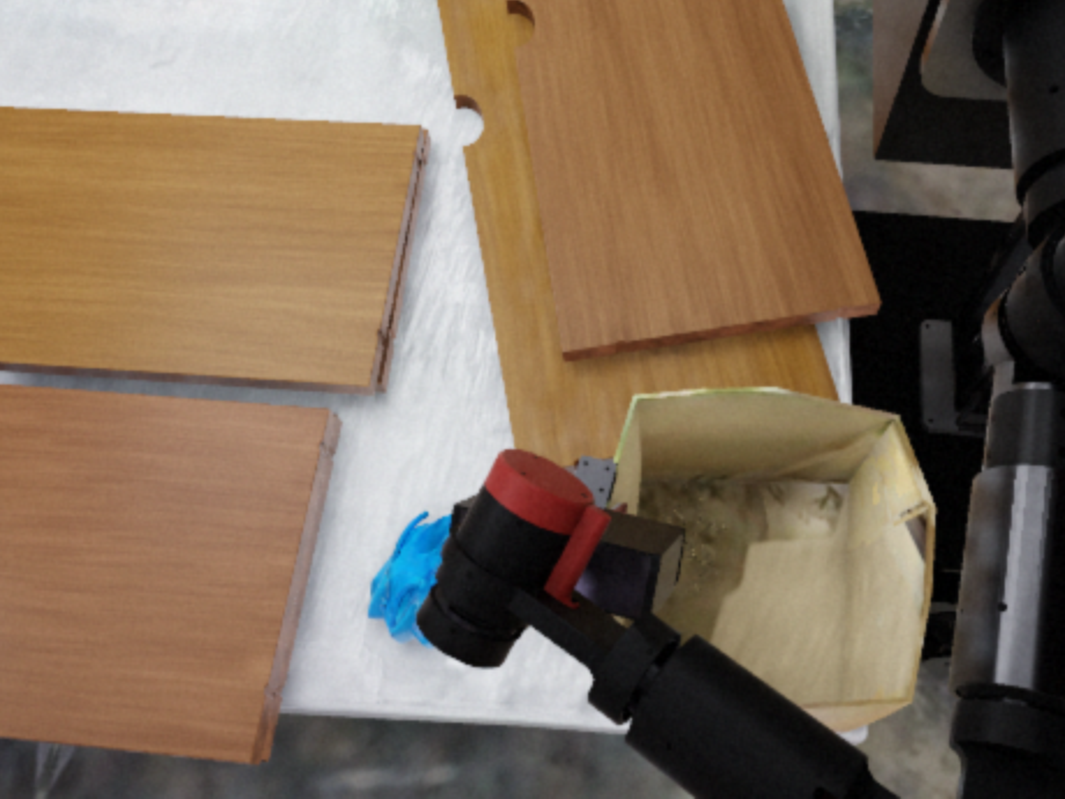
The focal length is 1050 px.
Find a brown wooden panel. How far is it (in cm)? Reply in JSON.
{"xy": [40, 605], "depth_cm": 92.8}
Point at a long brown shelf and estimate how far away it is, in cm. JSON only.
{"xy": [642, 54], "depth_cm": 118.5}
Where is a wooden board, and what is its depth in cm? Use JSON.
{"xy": [385, 374], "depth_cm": 105.3}
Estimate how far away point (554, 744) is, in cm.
158.3
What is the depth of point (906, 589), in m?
0.80
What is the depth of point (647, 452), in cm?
92.4
